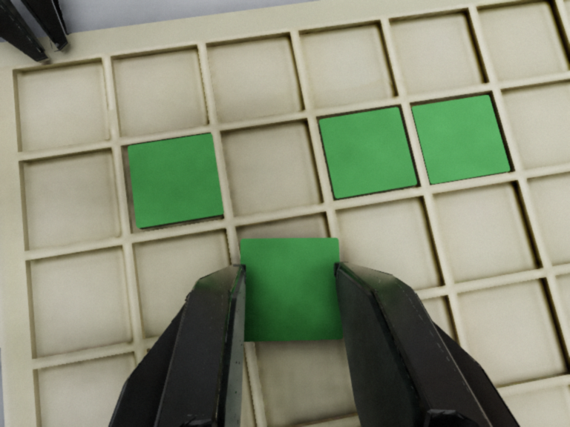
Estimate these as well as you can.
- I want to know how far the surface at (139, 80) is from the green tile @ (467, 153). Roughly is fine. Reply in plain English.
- That's roughly 10 cm.
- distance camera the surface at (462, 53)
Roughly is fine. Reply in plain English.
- Its depth is about 13 cm.
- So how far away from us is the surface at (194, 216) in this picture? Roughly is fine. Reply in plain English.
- 12 cm from the camera.
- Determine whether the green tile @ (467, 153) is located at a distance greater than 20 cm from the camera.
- no
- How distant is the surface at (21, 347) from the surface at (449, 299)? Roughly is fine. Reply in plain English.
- The distance is about 12 cm.
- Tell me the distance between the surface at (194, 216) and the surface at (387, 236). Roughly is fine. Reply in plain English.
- ~6 cm
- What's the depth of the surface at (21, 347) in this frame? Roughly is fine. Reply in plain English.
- The depth is 11 cm.
